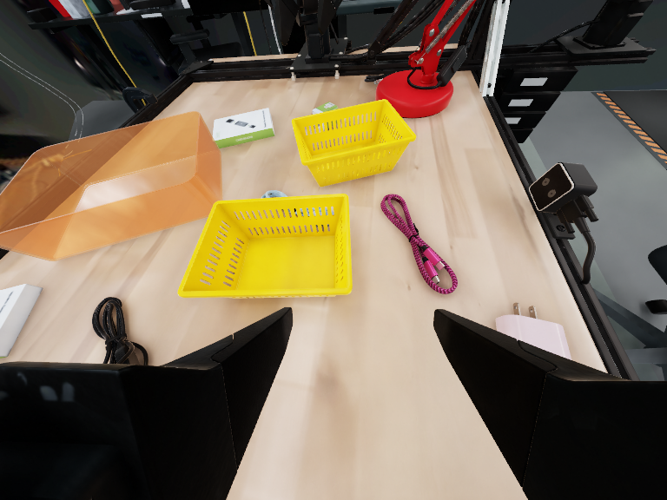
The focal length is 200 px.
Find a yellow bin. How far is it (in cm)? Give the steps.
Pixel: (378, 161)
Edges: (299, 154), (410, 129)
Size in pixels = √((410 - 299)² + (154 - 129)²) = 114 px
Actual size ≈ 15.2 cm
Depth = focal length × actual size / size in pixels = 200 × 15.2 / 114 = 26.7 cm
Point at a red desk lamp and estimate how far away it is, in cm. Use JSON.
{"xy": [415, 103], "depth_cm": 36.2}
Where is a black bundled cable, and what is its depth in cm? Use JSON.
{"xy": [123, 345], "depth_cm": 19.7}
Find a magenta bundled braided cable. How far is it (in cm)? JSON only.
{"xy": [416, 239], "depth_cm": 23.4}
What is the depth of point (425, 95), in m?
0.37
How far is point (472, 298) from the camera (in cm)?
20.7
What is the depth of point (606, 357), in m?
0.17
